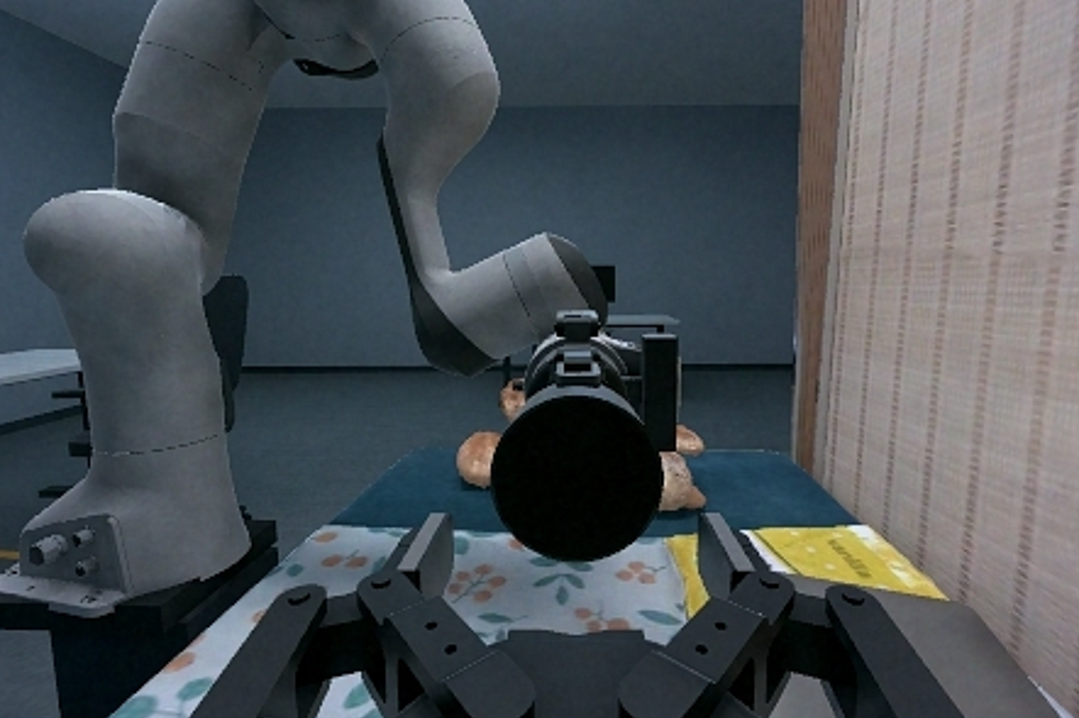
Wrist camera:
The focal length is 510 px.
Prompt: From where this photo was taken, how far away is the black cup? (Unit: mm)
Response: 294 mm.

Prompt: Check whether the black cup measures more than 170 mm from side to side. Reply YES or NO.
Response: NO

